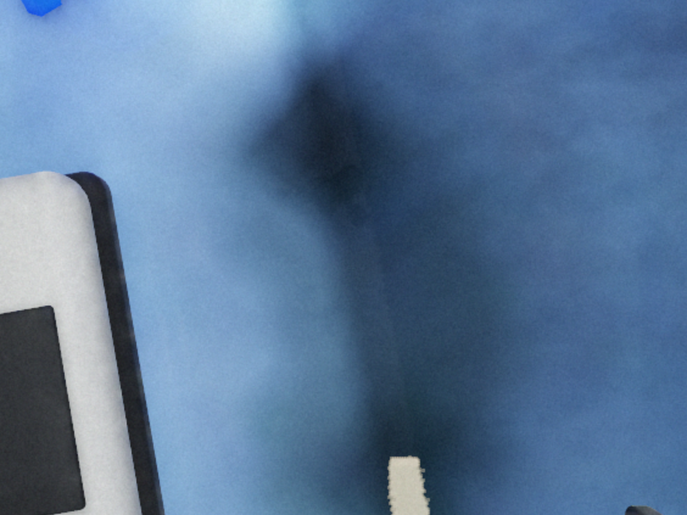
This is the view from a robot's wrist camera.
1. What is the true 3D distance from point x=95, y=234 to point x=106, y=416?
20.2 cm
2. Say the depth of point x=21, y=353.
77.7 cm
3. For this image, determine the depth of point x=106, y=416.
80.0 cm
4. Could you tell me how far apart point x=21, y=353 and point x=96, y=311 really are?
8.2 cm
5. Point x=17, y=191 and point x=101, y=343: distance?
17.1 cm
